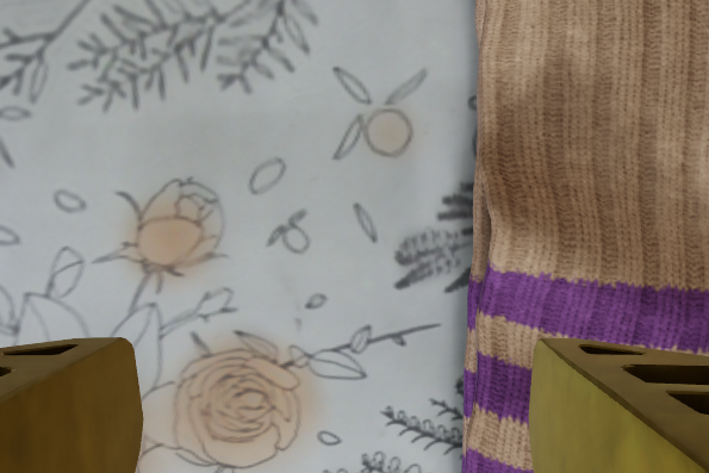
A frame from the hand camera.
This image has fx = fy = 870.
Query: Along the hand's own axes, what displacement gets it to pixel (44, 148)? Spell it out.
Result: Six centimetres left; one centimetre up; eight centimetres forward
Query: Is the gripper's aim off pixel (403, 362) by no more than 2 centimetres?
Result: No
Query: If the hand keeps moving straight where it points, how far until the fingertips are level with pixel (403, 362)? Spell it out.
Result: Seven centimetres
